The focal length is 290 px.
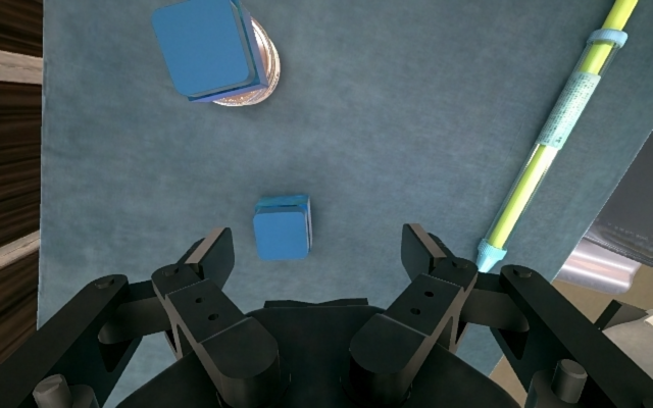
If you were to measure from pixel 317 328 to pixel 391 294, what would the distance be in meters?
0.374

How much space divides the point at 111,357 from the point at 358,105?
1.043ft

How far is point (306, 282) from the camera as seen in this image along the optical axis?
16.44 inches

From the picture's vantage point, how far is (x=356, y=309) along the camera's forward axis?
0.083 meters

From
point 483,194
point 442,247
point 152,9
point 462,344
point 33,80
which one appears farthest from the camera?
point 33,80

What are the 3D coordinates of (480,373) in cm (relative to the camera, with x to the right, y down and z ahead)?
(3.3, 3.7, 6.4)

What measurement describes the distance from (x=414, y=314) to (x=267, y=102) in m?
0.320

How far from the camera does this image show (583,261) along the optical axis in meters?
0.798

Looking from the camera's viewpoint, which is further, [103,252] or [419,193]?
[103,252]

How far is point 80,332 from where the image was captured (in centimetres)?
7.5

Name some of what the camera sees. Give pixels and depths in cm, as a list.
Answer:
- blue cube (229, 63): 21.6 cm
- long yellow-green rod (507, 219): 35.9 cm

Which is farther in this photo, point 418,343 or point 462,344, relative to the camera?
point 462,344

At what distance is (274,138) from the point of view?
355 millimetres

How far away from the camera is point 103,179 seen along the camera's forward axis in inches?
14.61

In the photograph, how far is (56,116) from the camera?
34.8cm

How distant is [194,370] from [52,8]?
1.435ft

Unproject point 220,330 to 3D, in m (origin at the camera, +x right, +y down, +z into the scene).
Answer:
(-0.024, 0.029, 0.067)

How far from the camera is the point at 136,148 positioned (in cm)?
35.9
